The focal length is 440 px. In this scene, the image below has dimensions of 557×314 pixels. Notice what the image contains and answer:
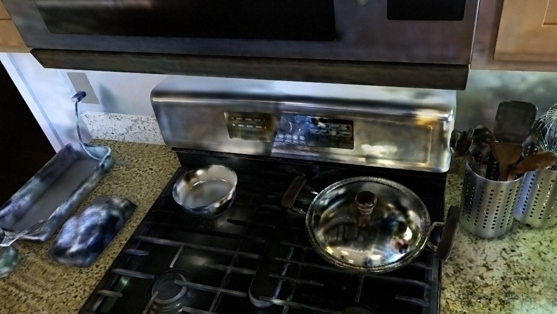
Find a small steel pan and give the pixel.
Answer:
(209, 191)

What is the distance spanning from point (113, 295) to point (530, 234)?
3.153 feet

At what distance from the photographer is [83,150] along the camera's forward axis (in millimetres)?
1454

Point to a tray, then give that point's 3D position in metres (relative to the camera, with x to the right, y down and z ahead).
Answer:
(42,208), at (-0.683, 0.148, 1.315)

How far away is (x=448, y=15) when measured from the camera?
0.550 m

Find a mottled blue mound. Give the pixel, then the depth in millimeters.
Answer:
(81,236), 1166 millimeters

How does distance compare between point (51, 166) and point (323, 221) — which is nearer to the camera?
point (323, 221)

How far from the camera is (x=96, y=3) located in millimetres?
705

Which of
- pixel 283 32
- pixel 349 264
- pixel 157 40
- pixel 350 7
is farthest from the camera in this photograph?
pixel 349 264

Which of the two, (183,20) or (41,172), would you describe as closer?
(183,20)

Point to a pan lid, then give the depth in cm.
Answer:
(365, 215), 94.5 cm

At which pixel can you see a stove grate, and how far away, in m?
(123,258), 1.104 m

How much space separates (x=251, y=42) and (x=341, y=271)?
55.3 centimetres

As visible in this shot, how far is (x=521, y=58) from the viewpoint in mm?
630

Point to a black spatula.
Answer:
(511, 128)

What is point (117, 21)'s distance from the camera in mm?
715

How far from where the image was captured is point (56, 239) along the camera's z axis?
117.4 centimetres

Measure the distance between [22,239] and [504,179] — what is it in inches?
48.02

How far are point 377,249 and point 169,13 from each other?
587 mm

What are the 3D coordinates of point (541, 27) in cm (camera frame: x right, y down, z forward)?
(36.2, -17.7, 59.4)

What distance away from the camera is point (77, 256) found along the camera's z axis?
1122mm

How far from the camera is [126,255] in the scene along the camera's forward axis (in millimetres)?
1111

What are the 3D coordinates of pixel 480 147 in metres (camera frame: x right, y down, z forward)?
(0.441, -0.021, 0.951)
